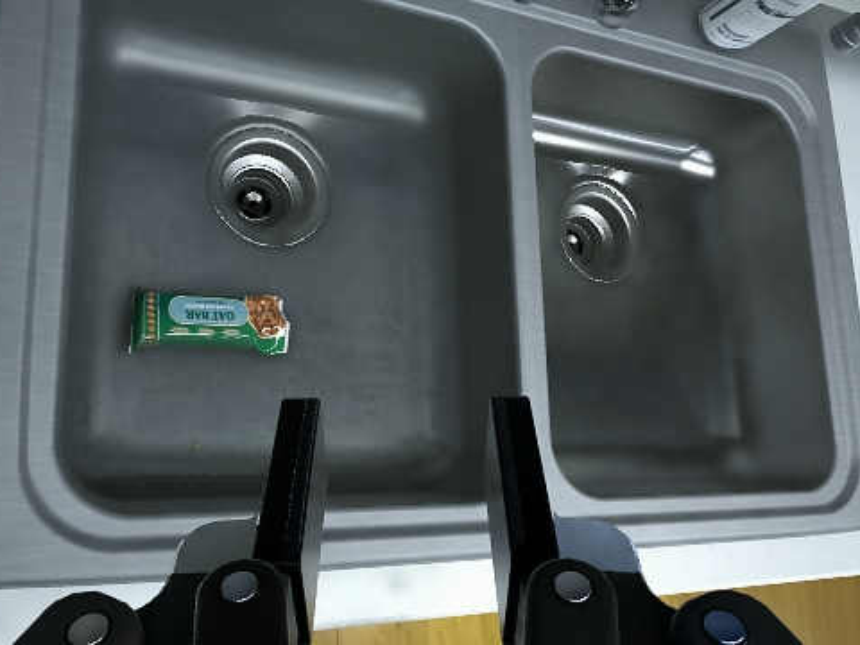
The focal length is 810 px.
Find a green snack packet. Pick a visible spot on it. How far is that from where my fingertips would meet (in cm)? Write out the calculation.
Where the fingertips would meet: pixel (405, 434), depth ≈ 15.2 cm
Green snack packet: pixel (178, 328), depth ≈ 65.6 cm
Forward = object depth − fingertip depth = 65.6 − 15.2 = 50.4 cm
Right of the fingertips ≈ -18.2 cm
Down from the fingertips ≈ -1.6 cm
Total distance = √(forward² + right² + down²) = √(50.4² + (-18.2)² + (-1.6)²) = 53.6 cm
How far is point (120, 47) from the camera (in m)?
0.690
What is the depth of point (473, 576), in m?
0.615
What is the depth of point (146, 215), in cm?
68.4
